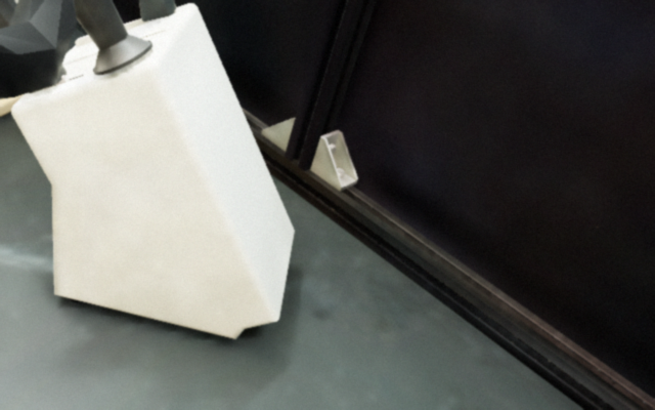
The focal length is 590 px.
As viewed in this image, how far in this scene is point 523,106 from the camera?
32.1 centimetres

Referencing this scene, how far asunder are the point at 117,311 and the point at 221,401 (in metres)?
0.07

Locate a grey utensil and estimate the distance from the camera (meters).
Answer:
[116, 54], 0.214 meters

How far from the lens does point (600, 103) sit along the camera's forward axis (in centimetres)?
29.6

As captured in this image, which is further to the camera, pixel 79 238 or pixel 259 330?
pixel 259 330

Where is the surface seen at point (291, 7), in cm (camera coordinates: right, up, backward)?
(-2.4, 13.2, -39.7)

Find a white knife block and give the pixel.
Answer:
[130,243]

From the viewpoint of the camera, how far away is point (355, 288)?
35.4cm

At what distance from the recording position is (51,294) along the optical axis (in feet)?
0.95

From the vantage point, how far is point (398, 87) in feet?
1.20

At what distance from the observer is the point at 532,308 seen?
36.1cm

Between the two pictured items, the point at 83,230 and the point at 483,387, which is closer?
the point at 83,230

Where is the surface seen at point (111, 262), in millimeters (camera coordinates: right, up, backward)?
(-97, -26, -267)

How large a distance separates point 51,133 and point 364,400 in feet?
0.61

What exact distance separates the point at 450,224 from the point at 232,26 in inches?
8.46

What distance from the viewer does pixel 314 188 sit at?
404mm

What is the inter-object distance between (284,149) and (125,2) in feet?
0.71

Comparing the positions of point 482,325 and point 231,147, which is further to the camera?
point 482,325

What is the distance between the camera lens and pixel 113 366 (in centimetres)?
26.8
